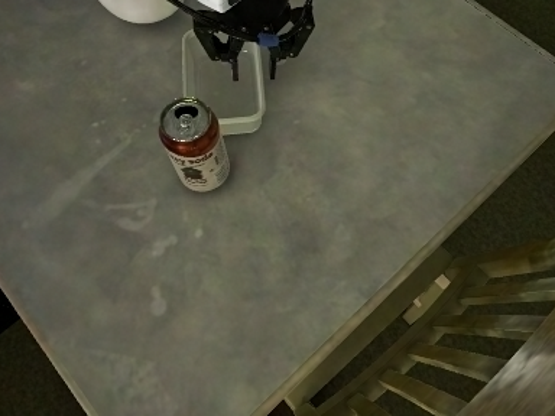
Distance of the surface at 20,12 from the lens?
28.2 in, roughly.
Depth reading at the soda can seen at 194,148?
19.4 in from the camera.
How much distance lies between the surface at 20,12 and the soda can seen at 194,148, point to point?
Roughly 17.5 in in a straight line.
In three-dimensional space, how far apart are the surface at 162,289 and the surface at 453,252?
Close to 39.7 in.
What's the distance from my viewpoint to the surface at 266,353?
I'd estimate 20.4 in.
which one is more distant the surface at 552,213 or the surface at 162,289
Farther: the surface at 552,213
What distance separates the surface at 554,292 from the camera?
Around 20.7 in.
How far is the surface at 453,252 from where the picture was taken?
It's roughly 52.3 in from the lens.
